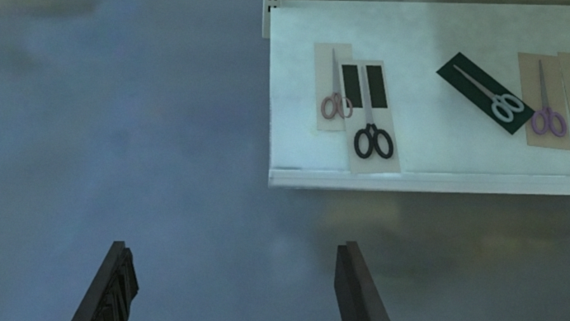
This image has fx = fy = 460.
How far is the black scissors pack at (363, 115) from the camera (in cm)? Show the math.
Actual size: about 8.4 cm
Opposite edges: (344, 118), (391, 113)
Size in pixels = sqrt((391 - 344)^2 + (118 - 113)^2) = 47 px
Depth = focal length * actual size / size in pixels = 460 * 8.4 / 47 = 82.2 cm
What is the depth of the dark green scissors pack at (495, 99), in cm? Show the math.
Actual size: about 16.5 cm
Opposite edges: (448, 61), (524, 123)
Size in pixels = sqrt((524 - 448)^2 + (123 - 61)^2) = 98 px
Depth = focal length * actual size / size in pixels = 460 * 16.5 / 98 = 77.4 cm
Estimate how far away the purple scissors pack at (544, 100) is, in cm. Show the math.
Actual size: about 7.1 cm
Opposite edges: (525, 103), (564, 98)
Size in pixels = sqrt((564 - 525)^2 + (103 - 98)^2) = 39 px
Depth = focal length * actual size / size in pixels = 460 * 7.1 / 39 = 83.7 cm
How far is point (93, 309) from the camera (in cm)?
13.4
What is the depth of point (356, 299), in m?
0.138
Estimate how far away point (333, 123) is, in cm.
78.3
